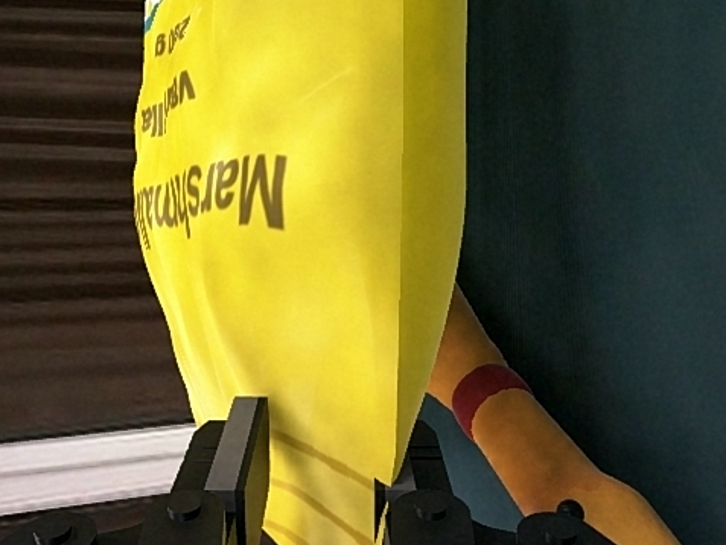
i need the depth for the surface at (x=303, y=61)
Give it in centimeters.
15 centimeters
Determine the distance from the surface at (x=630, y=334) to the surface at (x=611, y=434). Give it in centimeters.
3 centimeters
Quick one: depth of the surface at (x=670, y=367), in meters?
0.17 meters
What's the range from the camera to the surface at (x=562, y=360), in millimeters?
210 millimeters
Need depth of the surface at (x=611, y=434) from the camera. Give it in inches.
8 inches
